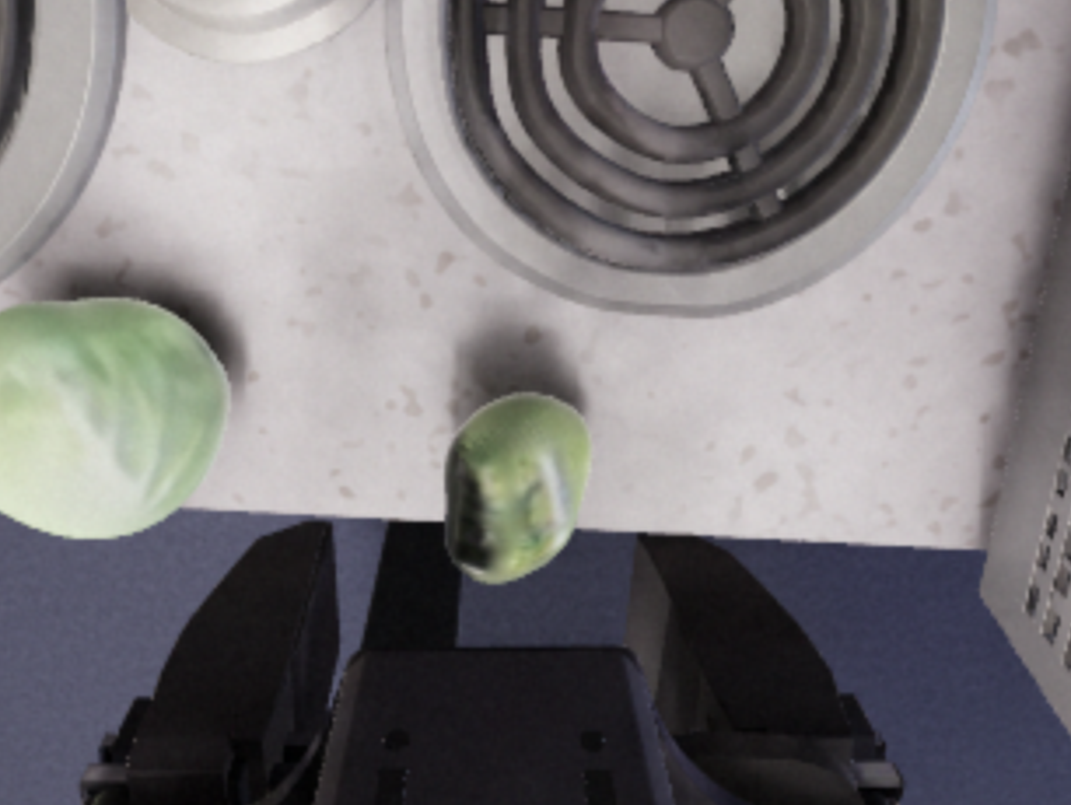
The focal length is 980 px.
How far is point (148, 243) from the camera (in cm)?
22.0
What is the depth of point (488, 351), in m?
0.23
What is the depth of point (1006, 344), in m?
0.22
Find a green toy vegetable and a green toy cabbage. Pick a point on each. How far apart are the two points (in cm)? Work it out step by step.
Green toy vegetable: at (540, 470), depth ~ 19.8 cm
Green toy cabbage: at (64, 379), depth ~ 17.6 cm
Gap across the image ~ 8.9 cm
Depth gap = 19.8 - 17.6 = 2.2 cm
Distance = sqrt(gap across the image**2 + depth gap**2) = sqrt(8.9**2 + 2.2**2) = 9.2 cm
